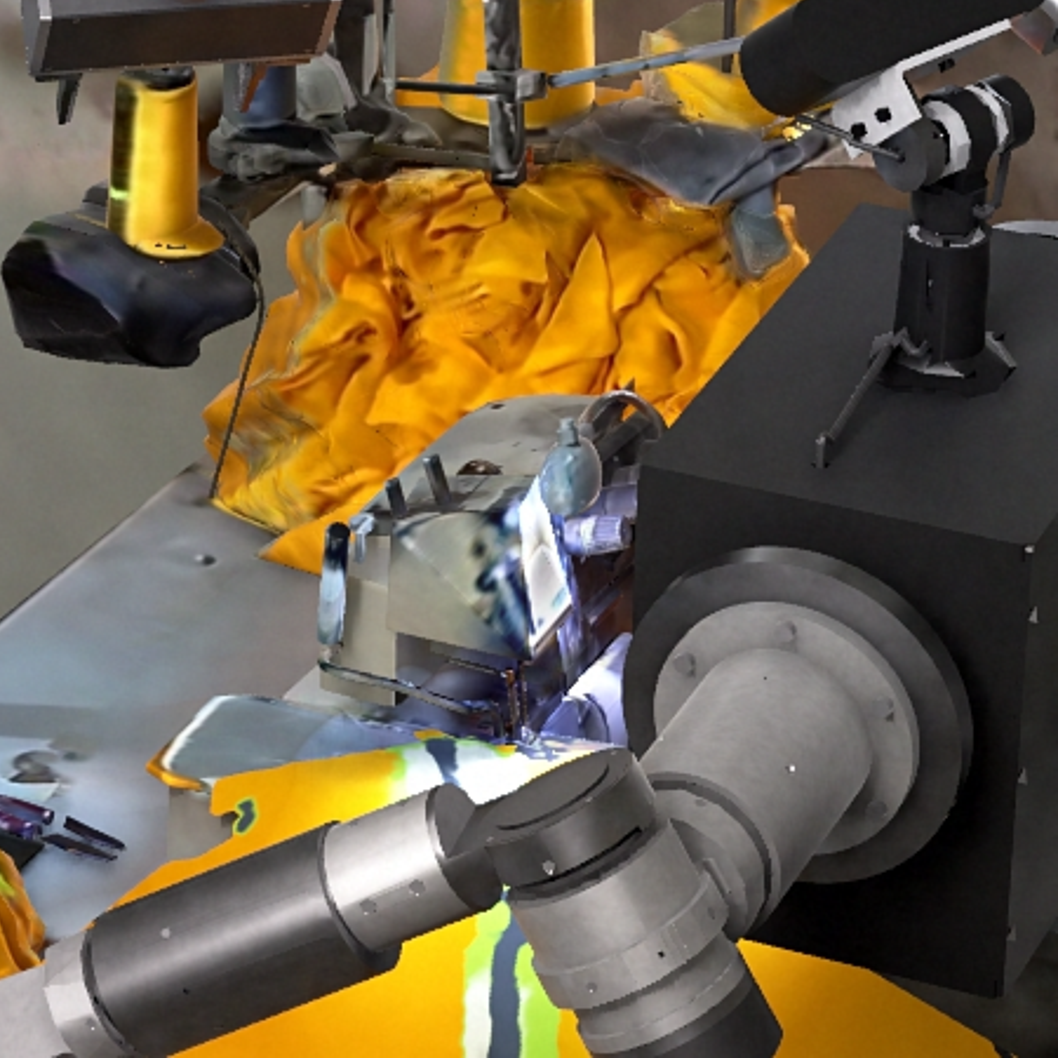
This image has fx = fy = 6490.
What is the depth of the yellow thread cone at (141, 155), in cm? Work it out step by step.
Physical span: about 4.8 cm
Edge pixels: (111, 155), (196, 155)
Span in the image = 196 - 111 = 85 px
Depth = focal length * physical span / span in the image = 6490 * 4.8 / 85 = 366.5 cm
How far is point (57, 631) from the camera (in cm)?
375.3
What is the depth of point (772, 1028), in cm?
263.8
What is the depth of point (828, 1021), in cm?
335.5
